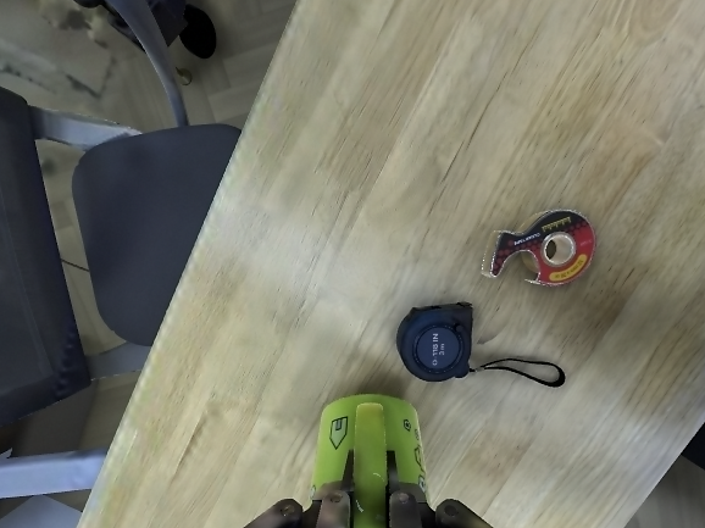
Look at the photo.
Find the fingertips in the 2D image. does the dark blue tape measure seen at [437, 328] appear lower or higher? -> higher
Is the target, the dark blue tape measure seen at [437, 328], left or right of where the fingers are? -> right
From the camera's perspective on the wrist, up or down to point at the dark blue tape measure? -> up
